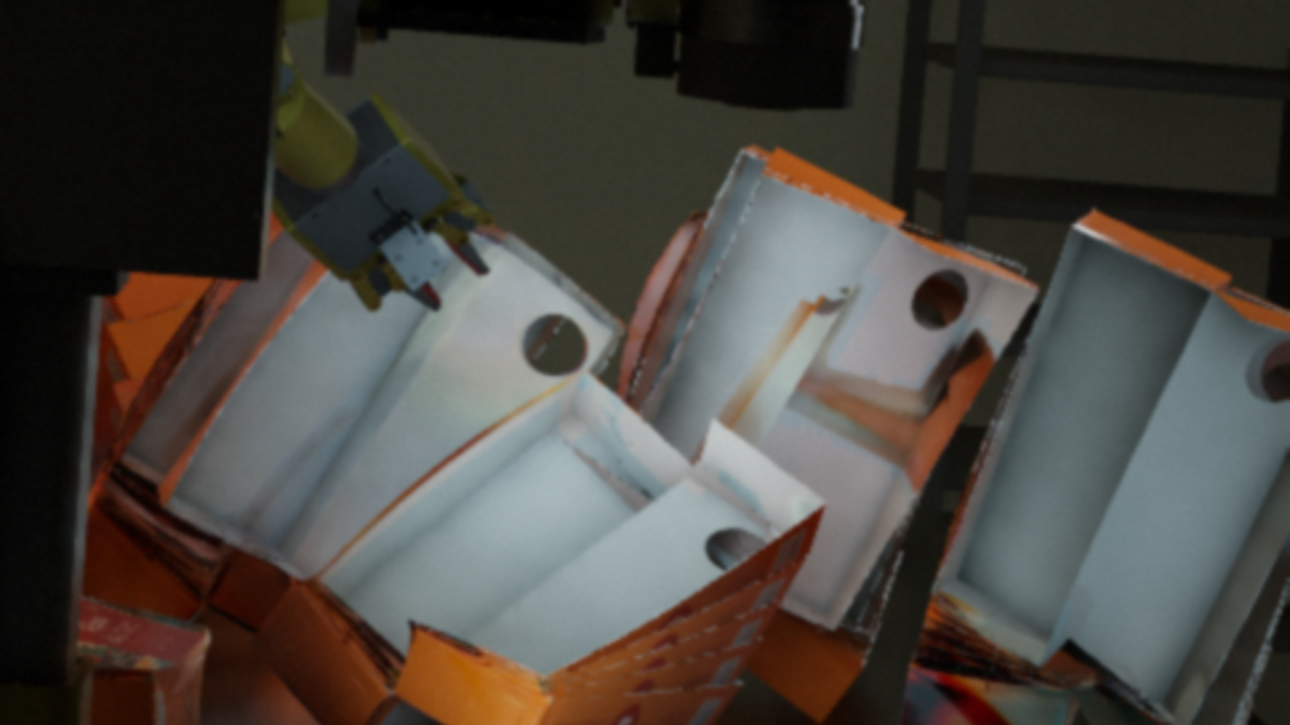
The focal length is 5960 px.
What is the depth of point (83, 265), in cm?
303.7
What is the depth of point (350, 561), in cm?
354.6
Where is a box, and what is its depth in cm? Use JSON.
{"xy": [1112, 553], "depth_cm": 345.2}
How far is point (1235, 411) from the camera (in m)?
3.434
